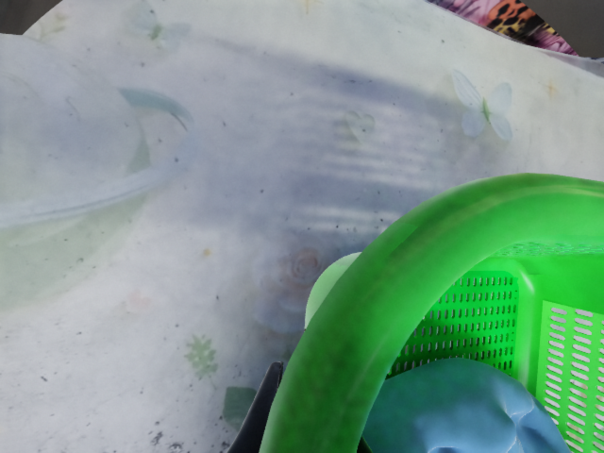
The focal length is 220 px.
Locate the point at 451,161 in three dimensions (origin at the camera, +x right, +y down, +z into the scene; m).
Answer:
(0.178, -0.077, 0.259)

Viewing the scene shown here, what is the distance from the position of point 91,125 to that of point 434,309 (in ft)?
0.948

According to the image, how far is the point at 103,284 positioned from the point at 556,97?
0.597 m

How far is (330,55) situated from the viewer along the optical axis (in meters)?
0.223

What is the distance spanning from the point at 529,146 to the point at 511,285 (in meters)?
0.243

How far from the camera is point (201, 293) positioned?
0.178 m

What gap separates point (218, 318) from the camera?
181 mm

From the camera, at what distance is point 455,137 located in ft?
0.863

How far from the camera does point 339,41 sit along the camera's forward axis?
226 millimetres

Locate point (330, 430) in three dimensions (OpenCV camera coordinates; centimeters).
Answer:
(0.4, 3.2, 3.4)

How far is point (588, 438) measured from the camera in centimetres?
15.6

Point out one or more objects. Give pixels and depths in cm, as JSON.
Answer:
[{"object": "green plastic basket", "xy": [518, 214], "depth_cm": 4.4}]

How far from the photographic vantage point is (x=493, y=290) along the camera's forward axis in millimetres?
175

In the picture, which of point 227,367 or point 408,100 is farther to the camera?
point 408,100

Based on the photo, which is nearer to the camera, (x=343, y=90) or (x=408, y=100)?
(x=343, y=90)

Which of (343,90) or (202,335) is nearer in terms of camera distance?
(202,335)

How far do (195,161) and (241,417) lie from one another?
21.7cm

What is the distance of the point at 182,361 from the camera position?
17.2cm
